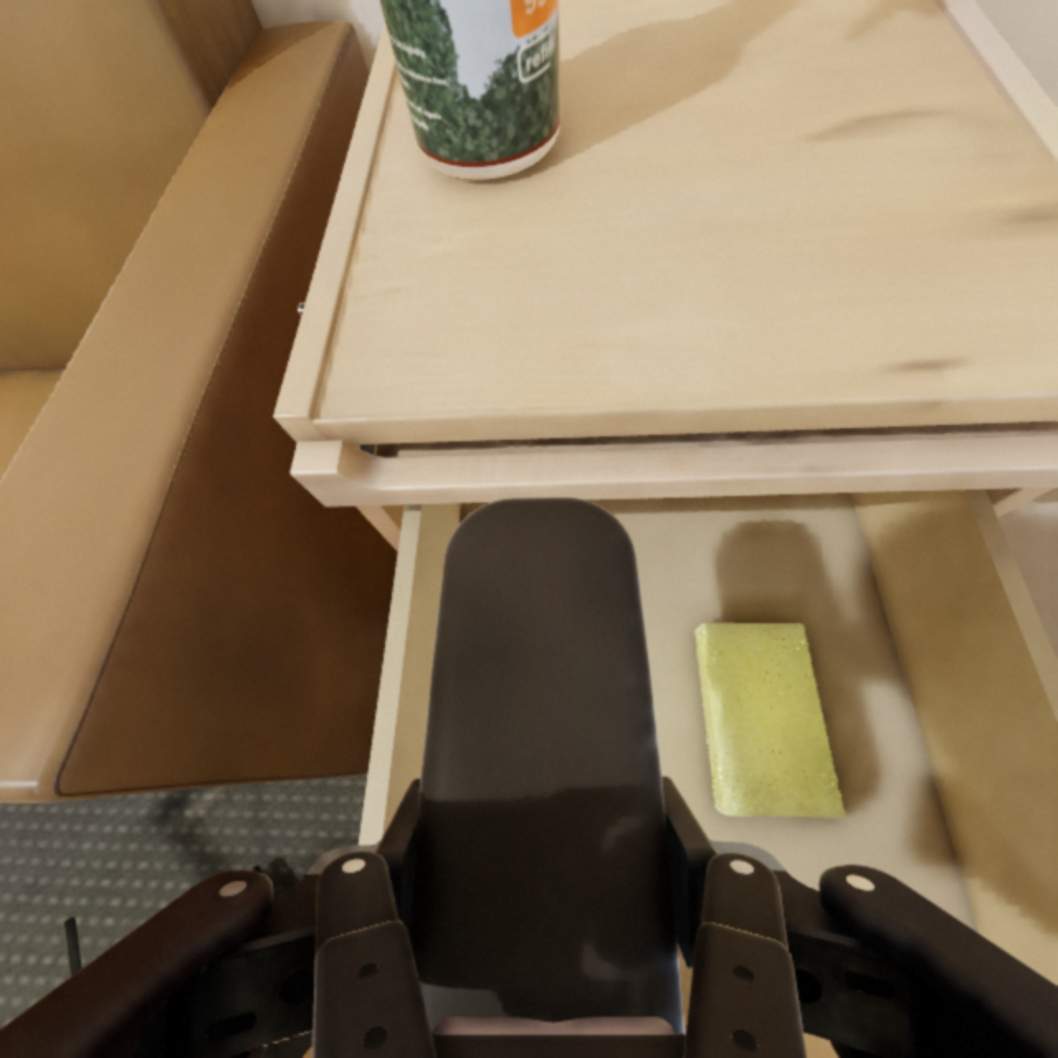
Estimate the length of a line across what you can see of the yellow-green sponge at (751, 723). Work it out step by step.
Real size ≈ 7.0 cm
Edges: (704, 730), (821, 714)
Size in the image = sqrt((821 - 704)^2 + (730 - 714)^2) = 118 px
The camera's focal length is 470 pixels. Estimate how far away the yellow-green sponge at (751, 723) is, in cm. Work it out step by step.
Distance from the camera = focal length * real size / size in the image = 470 * 7.0 / 118 = 27.9 cm
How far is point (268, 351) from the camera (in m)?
0.339
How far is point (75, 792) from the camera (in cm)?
20.4
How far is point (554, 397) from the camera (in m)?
0.208
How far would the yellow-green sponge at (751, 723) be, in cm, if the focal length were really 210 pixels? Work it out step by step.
Distance from the camera = focal length * real size / size in the image = 210 * 7.0 / 118 = 12.5 cm
